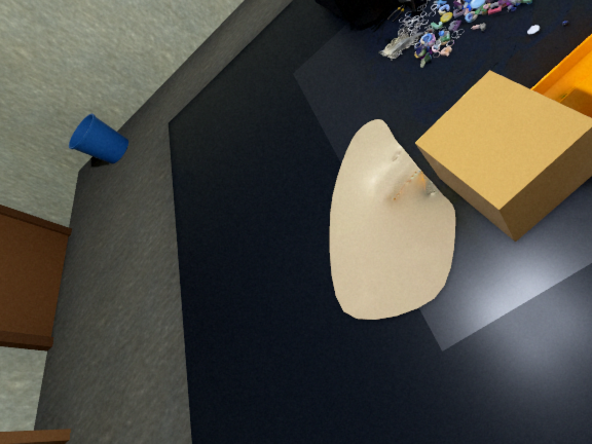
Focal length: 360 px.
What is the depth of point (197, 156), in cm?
207.6
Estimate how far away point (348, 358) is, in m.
1.072
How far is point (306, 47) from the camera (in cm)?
190.8
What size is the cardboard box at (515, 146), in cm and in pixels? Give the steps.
True span ~ 36.8 cm
Edge pixels: (465, 94), (565, 198)
Span in pixels = sqrt((565 - 465)**2 + (198 - 94)**2) = 144 px
